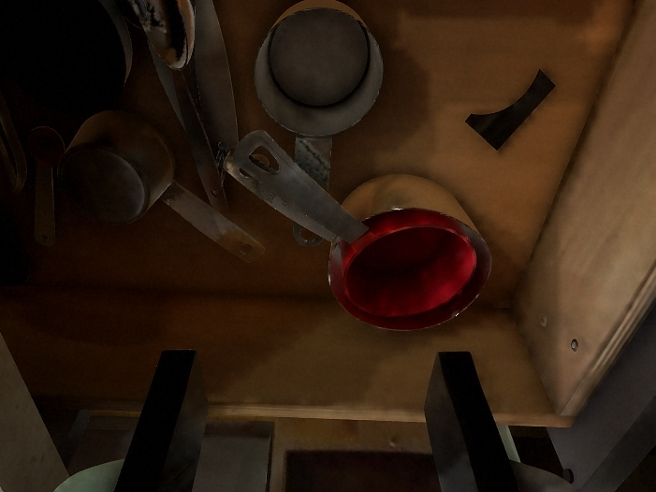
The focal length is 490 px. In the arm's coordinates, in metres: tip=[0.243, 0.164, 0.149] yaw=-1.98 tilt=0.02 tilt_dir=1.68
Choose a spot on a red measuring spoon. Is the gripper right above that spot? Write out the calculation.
Red measuring spoon: at (51, 141)
Spot straight below the gripper: (317, 99)
Offset right in the picture ≈ -0.146 m
Offset up in the picture ≈ -0.024 m
Picture right, in the arm's axes = (cos(yaw), sin(yaw)) = (cos(-1.98), sin(-1.98)) = (-0.398, -0.917)
Picture up, in the arm's axes = (-sin(yaw), cos(yaw)) = (0.917, -0.398)
Move = offset right × picture right + offset up × picture up = -0.146 × (-0.398, -0.917) + (-0.024) × (0.917, -0.398) = (0.036, 0.143) m
Target = tip + move = (0.243, 0.164) + (0.036, 0.143) = (0.279, 0.307) m
Distance to move = √(0.036² + 0.143²) = 0.147 m
Lined up (within 0.02 m)? 0.147 ≥ 0.02, so no
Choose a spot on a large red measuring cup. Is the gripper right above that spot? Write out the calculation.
Large red measuring cup: at (392, 249)
Spot straight below the gripper: (317, 99)
Offset right in the picture ≈ 0.047 m
Offset up in the picture ≈ -0.089 m
Picture right, in the arm's axes = (cos(yaw), sin(yaw)) = (cos(-1.98), sin(-1.98)) = (-0.398, -0.917)
Picture up, in the arm's axes = (-sin(yaw), cos(yaw)) = (0.917, -0.398)
Move = offset right × picture right + offset up × picture up = 0.047 × (-0.398, -0.917) + (-0.089) × (0.917, -0.398) = (-0.100, -0.008) m
Target = tip + move = (0.243, 0.164) + (-0.100, -0.008) = (0.143, 0.156) m
Distance to move = √((-0.100)² + (-0.008)²) = 0.100 m
Lined up (within 0.02 m)? 0.100 ≥ 0.02, so no
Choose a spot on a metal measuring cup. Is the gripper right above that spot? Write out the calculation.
Metal measuring cup: at (127, 172)
Spot straight below the gripper: (317, 99)
Offset right in the picture ≈ -0.093 m
Offset up in the picture ≈ -0.024 m
Picture right, in the arm's axes = (cos(yaw), sin(yaw)) = (cos(-1.98), sin(-1.98)) = (-0.398, -0.917)
Picture up, in the arm's axes = (-sin(yaw), cos(yaw)) = (0.917, -0.398)
Move = offset right × picture right + offset up × picture up = -0.093 × (-0.398, -0.917) + (-0.024) × (0.917, -0.398) = (0.015, 0.095) m
Target = tip + move = (0.243, 0.164) + (0.015, 0.095) = (0.258, 0.259) m
Distance to move = √(0.015² + 0.095²) = 0.096 m
Lined up (within 0.02 m)? 0.096 ≥ 0.02, so no
